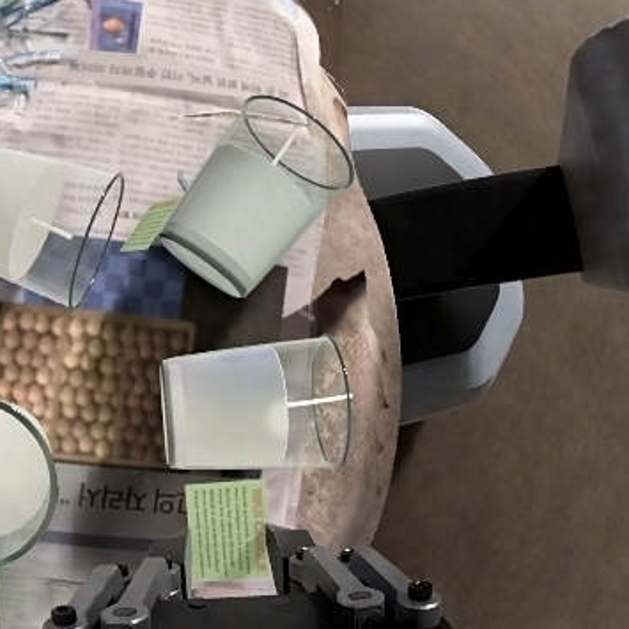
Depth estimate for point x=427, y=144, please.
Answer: 0.86 meters
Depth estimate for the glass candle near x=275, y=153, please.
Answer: 0.26 meters
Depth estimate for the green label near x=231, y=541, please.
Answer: 0.21 meters
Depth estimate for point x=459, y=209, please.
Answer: 0.67 meters
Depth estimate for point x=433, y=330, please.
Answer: 0.83 meters
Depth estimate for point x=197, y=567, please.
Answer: 0.21 meters
